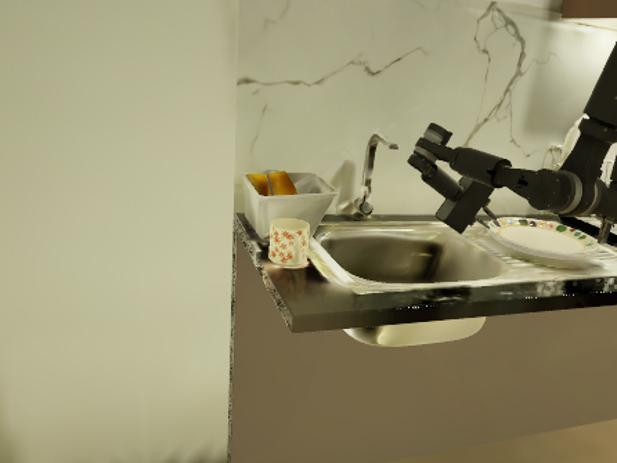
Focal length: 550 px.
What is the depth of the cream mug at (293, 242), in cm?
110.0
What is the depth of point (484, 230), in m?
1.60
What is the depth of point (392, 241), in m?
1.51
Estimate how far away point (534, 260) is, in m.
1.38
